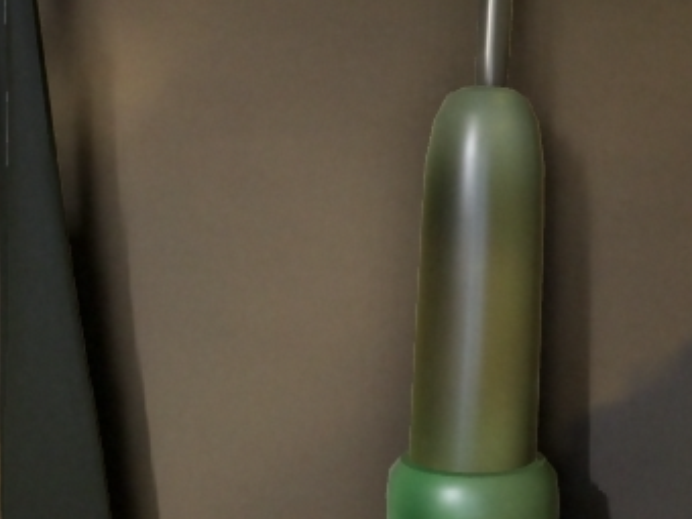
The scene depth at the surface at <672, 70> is 3.1 inches.
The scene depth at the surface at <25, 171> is 3.2 inches.
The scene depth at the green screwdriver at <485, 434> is 2.8 inches.
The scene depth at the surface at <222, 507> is 3.4 inches.
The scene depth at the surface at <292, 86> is 3.3 inches.
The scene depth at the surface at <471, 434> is 2.8 inches.
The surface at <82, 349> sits 3.3 inches from the camera.
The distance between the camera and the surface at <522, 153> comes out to 2.8 inches.
